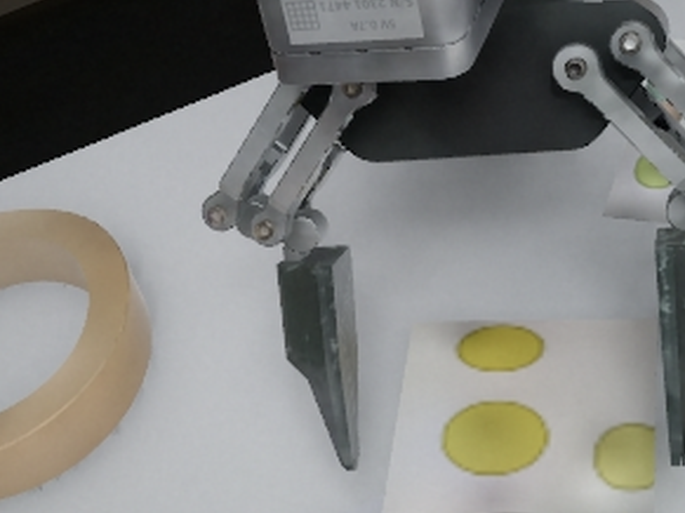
Distance of the sticker sheet located at 507,490 from the lens in centimeters? Return JSON.
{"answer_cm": 38.9}
How far do you reckon the surface at 606,17 is from the sticker sheet located at 507,490 in centimeters? Return JSON.
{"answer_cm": 13.1}
How do the surface at 674,161 and the surface at 526,194 compare, which is closer to the camera? Return JSON.
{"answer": "surface at 674,161"}
What is the distance between the surface at 205,321 and the surface at 526,194, measured point to point in centimeters? Return JSON.
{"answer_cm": 11.0}
So how far away from us is the surface at 606,17 in this picture in centimeters? Return JSON.
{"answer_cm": 33.3}
Which one is closer up, the surface at 455,462 or the surface at 205,321? Return JSON.
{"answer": "surface at 455,462"}
